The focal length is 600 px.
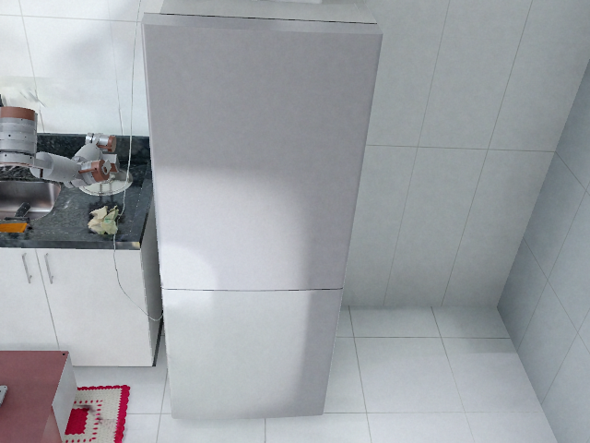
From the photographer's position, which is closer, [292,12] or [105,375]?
[292,12]

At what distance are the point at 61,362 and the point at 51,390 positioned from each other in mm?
151

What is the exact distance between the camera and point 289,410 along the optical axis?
9.014 feet

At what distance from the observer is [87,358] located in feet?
9.16

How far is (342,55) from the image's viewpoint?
1782 mm

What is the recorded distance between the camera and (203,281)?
7.388ft

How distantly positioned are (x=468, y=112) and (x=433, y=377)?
4.417ft

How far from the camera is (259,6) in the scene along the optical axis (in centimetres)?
189.3

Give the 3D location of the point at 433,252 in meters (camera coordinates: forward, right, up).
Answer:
(3.275, 0.753, -0.168)

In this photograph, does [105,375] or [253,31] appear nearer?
[253,31]

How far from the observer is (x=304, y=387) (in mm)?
2664

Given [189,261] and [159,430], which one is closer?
[189,261]

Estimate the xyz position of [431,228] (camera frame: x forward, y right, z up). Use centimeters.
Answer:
(317.5, 72.1, -3.6)

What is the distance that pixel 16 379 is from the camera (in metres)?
2.54

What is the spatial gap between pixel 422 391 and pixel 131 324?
4.807 feet

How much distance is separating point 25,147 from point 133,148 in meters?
1.09

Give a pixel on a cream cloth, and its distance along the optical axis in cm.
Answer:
[101, 226], 236.3 cm

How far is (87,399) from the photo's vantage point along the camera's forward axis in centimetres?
284.6
